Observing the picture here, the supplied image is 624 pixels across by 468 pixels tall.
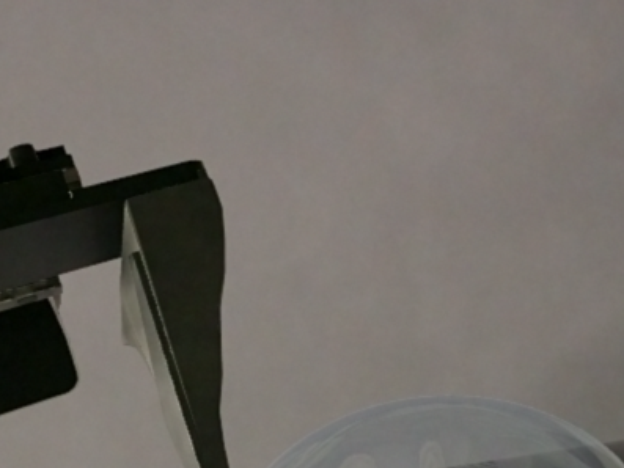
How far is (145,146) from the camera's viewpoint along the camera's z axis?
704 millimetres

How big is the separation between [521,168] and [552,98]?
0.146 feet

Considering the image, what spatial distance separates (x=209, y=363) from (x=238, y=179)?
42.5cm

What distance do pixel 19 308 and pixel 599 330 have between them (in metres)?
0.39

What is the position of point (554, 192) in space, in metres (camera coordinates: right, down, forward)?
(0.139, -0.024, 0.691)

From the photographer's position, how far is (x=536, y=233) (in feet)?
2.27

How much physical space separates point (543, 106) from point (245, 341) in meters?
0.22

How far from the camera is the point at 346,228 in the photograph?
2.292ft

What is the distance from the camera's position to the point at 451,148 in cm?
69.5

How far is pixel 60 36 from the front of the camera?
27.78 inches

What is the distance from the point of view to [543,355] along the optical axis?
0.69 m

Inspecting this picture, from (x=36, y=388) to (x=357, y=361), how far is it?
30.9 cm

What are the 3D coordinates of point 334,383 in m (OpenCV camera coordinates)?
(0.013, 0.086, 0.700)

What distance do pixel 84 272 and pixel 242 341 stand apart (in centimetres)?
9.5

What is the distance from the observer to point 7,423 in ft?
2.33

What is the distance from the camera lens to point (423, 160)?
696 mm

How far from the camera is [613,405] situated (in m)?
0.69

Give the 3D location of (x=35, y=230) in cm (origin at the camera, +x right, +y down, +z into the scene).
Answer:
(-6.2, -0.1, 29.1)
